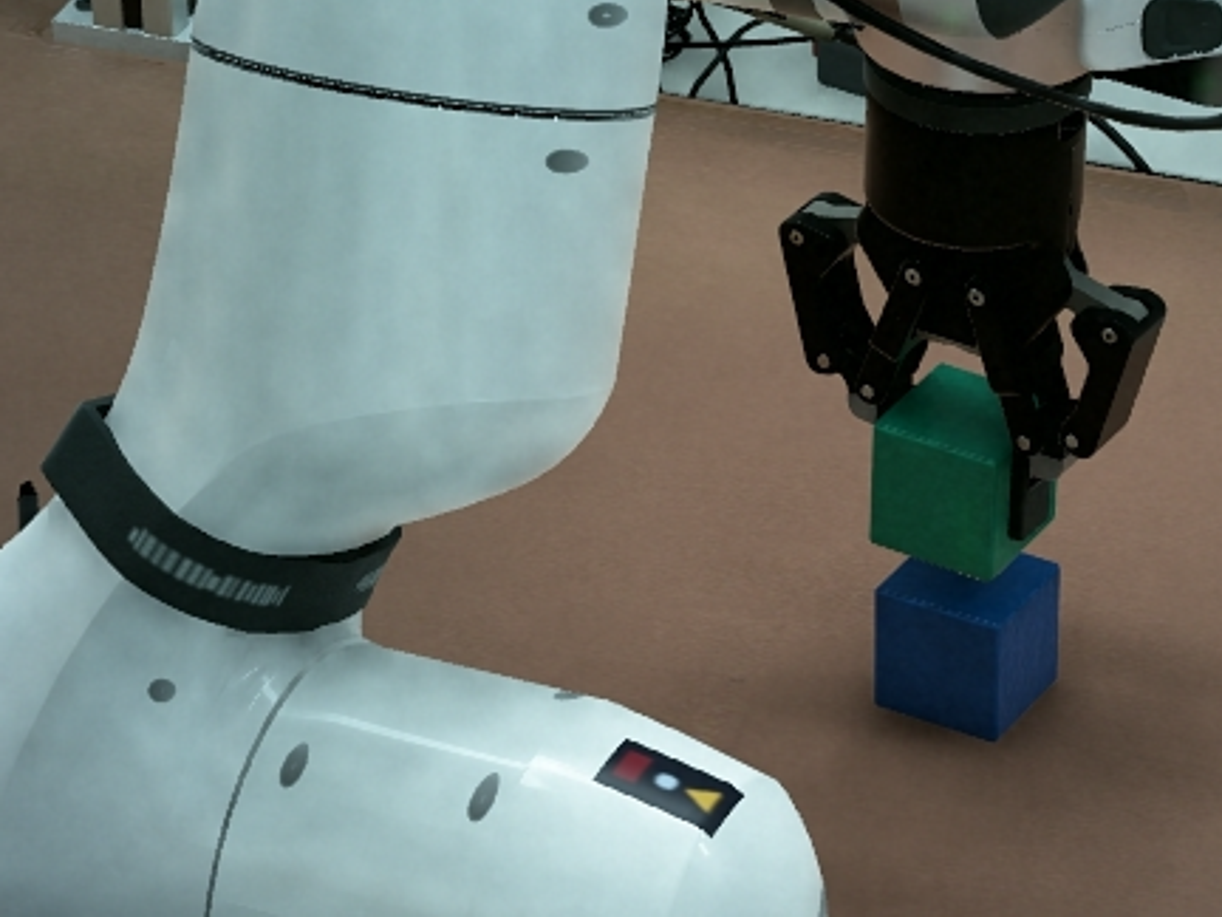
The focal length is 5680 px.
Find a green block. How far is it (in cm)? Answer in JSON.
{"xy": [963, 508], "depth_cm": 197.0}
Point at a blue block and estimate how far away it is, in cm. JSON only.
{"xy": [997, 652], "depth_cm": 199.9}
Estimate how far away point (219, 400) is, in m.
1.305
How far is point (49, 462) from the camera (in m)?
1.344
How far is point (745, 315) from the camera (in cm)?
228.0
